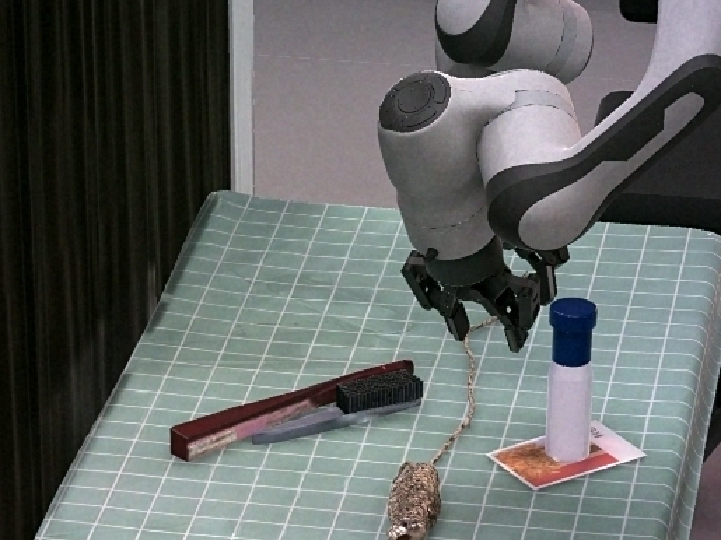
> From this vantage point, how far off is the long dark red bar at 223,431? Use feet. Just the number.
13.9
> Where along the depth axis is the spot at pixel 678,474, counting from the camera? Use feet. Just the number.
13.8
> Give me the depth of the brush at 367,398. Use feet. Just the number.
14.1
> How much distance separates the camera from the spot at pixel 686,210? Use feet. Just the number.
18.0
